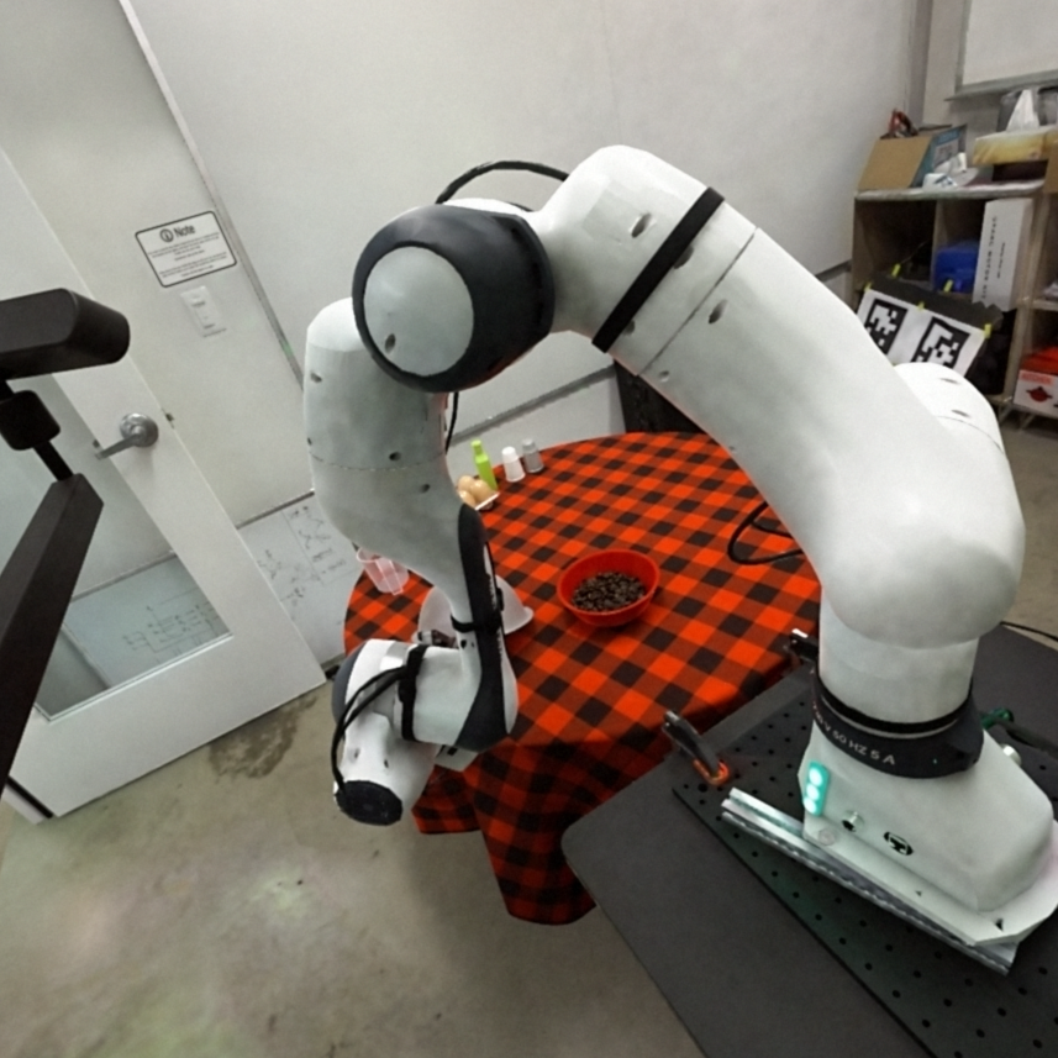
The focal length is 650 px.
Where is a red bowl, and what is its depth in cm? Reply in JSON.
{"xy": [643, 569], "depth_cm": 104.8}
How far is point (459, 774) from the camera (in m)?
1.07
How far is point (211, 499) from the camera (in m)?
1.83
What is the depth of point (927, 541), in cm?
33.8
